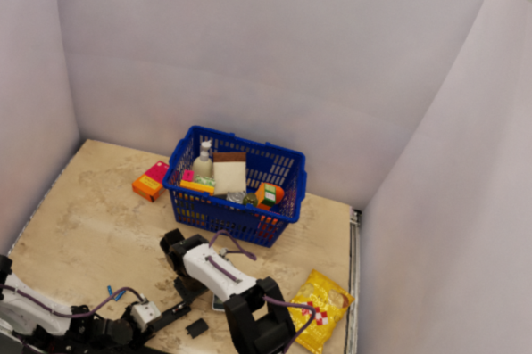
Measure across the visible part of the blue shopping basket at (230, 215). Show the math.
Physical size ≈ 39.5 cm
Edge pixels: (168, 167), (300, 204)
Size in the image = sqrt((300 - 168)^2 + (204 - 167)^2) = 137 px
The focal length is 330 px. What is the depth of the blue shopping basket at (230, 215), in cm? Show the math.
Distance from the camera = focal length * physical size / size in the image = 330 * 39.5 / 137 = 95.1 cm
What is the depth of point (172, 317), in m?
0.888
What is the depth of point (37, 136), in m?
1.002
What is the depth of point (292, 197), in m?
0.996
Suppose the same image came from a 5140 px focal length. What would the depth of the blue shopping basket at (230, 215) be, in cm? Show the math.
Distance from the camera = focal length * physical size / size in the image = 5140 * 39.5 / 137 = 1482.0 cm
